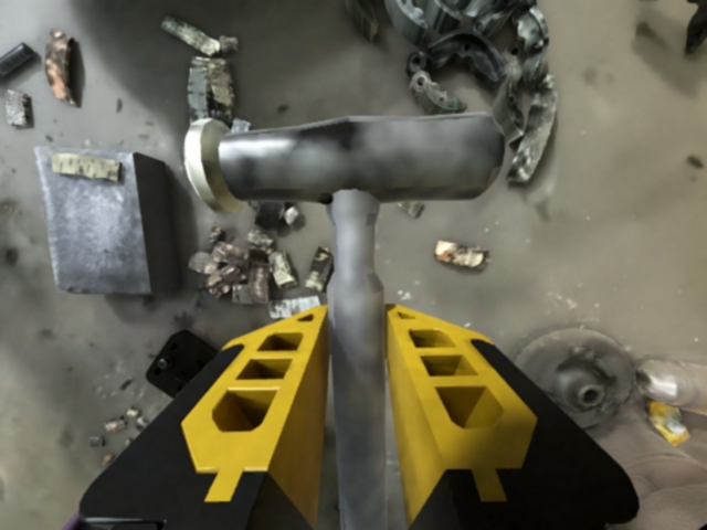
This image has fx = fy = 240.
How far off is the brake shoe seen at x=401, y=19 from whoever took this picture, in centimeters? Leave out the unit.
20.8
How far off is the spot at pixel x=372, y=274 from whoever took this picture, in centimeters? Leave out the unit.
8.2
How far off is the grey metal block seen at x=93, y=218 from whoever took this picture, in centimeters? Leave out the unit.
21.8
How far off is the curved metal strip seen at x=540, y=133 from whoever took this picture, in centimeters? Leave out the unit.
21.2
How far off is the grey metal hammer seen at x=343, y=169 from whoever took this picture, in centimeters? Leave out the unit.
6.8
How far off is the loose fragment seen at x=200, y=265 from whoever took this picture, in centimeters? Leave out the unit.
25.2
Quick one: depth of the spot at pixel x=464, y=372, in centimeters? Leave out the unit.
6.0
